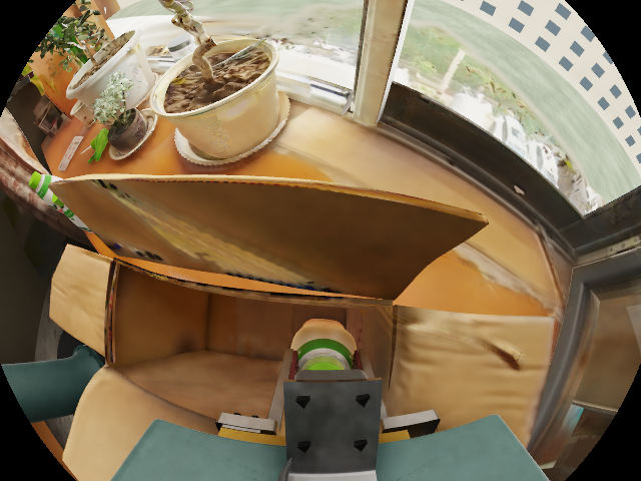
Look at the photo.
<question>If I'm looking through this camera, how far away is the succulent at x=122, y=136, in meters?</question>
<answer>Looks like 0.354 meters.</answer>
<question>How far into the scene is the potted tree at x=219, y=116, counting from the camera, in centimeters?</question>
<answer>Its depth is about 26.7 centimeters.</answer>
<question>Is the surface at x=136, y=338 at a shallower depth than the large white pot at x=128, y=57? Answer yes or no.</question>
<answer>Yes.</answer>
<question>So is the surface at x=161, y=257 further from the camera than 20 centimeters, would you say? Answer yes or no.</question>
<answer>No.</answer>
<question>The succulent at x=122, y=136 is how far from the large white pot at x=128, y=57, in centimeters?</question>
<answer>21.5 centimeters or so.</answer>
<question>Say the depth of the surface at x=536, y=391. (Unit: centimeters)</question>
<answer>Estimated at 6.6 centimeters.</answer>
